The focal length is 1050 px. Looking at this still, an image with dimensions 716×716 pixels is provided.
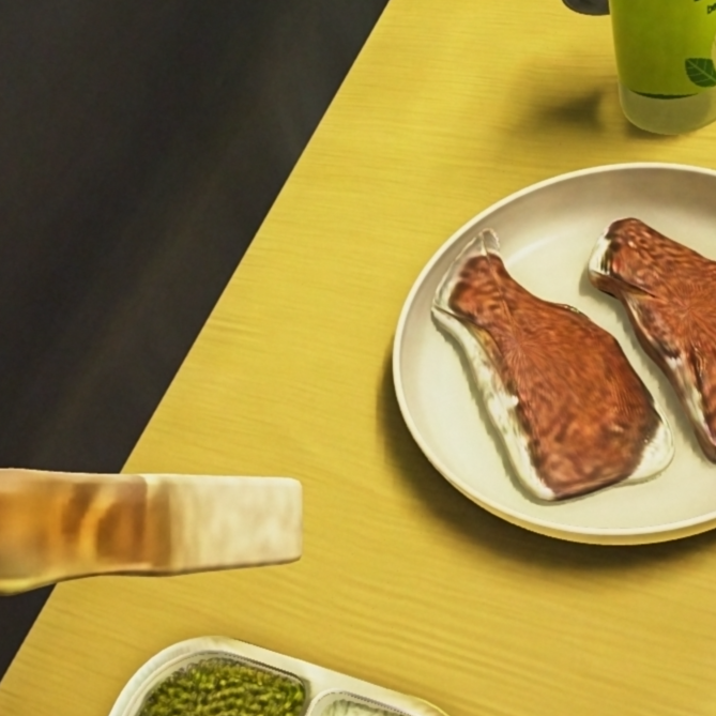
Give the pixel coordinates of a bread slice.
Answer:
(204,522)

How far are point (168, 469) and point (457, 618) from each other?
179mm

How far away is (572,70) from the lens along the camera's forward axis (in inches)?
25.37

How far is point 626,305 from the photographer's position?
513 millimetres

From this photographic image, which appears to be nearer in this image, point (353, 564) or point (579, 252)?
point (353, 564)

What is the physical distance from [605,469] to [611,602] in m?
0.058

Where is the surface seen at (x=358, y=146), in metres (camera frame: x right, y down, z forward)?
(0.000, -0.132, 0.659)

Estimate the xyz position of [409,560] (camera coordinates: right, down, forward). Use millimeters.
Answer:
(24, 92, 480)

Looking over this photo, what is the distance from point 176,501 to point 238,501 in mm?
20

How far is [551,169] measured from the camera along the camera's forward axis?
0.600 m

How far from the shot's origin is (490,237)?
549mm

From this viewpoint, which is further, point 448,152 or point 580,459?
point 448,152

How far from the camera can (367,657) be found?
458mm

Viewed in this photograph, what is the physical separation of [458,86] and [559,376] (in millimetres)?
251

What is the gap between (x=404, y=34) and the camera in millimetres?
712

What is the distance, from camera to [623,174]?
542 mm

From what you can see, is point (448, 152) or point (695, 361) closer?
point (695, 361)

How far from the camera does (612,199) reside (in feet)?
1.811
